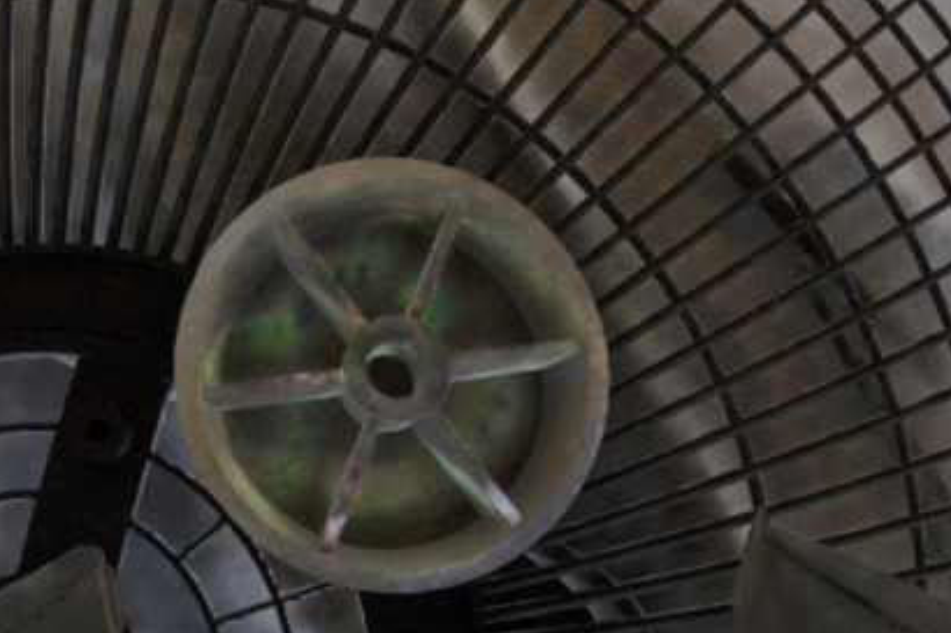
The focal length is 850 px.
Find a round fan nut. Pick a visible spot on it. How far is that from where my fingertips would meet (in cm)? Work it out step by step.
Where the fingertips would meet: at (434, 589), depth ≈ 9.3 cm
Round fan nut: at (337, 399), depth ≈ 11.3 cm
Forward = object depth − fingertip depth = 11.3 − 9.3 = 2.0 cm
Right of the fingertips ≈ -1.2 cm
Down from the fingertips ≈ -2.0 cm
Distance = √(forward² + right² + down²) = √(2.0² + (-1.2)² + (-2.0)²) = 3.1 cm
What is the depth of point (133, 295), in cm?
11.7
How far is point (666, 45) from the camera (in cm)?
13.1
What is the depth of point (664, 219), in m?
0.154
